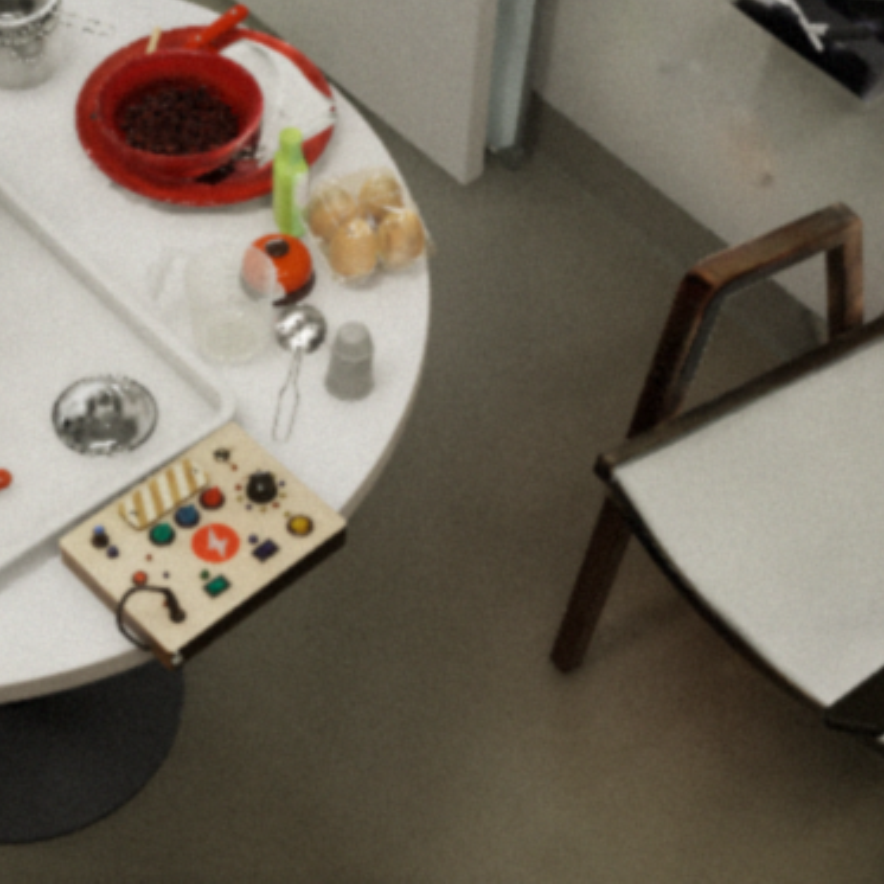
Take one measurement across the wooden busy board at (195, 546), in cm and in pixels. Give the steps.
Physical span ≈ 19.9 cm
Edges: (109, 611), (293, 474)
Span in pixels = sqrt((293 - 109)^2 + (611 - 474)^2) = 229 px
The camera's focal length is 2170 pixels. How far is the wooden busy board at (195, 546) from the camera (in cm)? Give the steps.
Depth = focal length * physical span / span in pixels = 2170 * 19.9 / 229 = 188.6 cm
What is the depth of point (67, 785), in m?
2.500
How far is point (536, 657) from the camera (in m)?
2.623
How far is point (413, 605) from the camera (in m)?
2.674
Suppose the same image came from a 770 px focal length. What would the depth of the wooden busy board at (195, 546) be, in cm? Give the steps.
Depth = focal length * physical span / span in pixels = 770 * 19.9 / 229 = 66.9 cm
